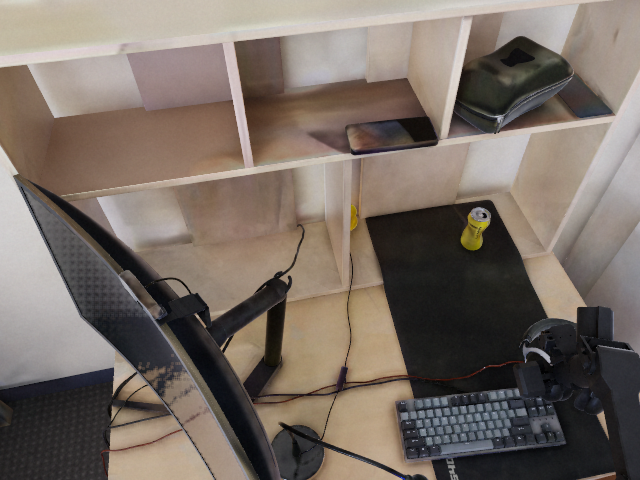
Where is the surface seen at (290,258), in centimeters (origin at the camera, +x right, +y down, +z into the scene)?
(-8.3, 5.2, 143.5)

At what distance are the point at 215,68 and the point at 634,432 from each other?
976 millimetres

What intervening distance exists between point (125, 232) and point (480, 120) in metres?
0.99

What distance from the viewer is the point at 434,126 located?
1.04 meters

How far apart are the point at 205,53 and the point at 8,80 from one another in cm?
35.4

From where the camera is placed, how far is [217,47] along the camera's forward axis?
40.52 inches

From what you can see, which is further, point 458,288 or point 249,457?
point 458,288

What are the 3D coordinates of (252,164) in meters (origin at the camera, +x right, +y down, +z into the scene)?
(-0.129, -0.145, 0.979)

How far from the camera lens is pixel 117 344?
43.07 inches

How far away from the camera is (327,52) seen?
1.14 meters

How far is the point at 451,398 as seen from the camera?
1.15 meters

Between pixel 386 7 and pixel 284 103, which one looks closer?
pixel 386 7

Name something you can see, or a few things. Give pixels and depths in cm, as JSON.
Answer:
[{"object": "black zipped case", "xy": [493, 85], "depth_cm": 94.9}, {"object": "webcam", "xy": [196, 306], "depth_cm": 74.3}, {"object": "computer monitor", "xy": [184, 361], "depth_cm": 66.6}]

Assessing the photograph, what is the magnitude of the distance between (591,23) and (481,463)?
993 millimetres

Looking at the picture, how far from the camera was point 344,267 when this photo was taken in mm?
1300

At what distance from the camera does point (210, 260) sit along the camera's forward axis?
4.720 feet

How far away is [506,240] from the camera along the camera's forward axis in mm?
1450

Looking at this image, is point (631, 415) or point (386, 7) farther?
point (386, 7)
